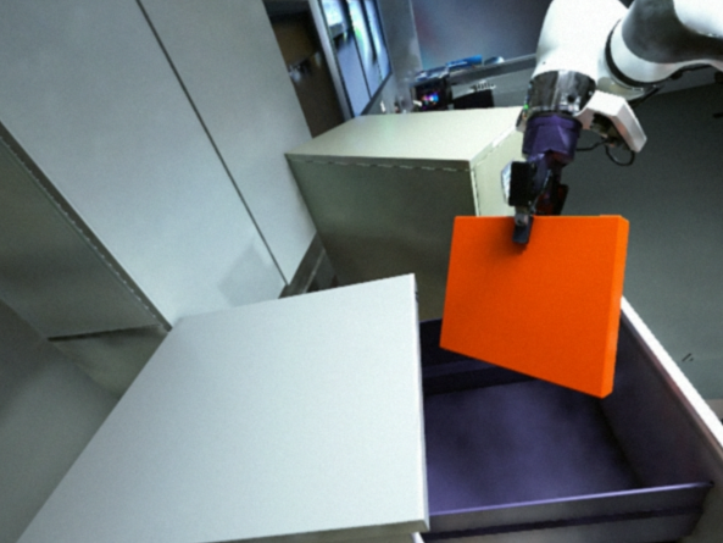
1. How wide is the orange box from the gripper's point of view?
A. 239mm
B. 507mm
A. 239mm
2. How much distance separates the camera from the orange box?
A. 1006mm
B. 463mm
B. 463mm
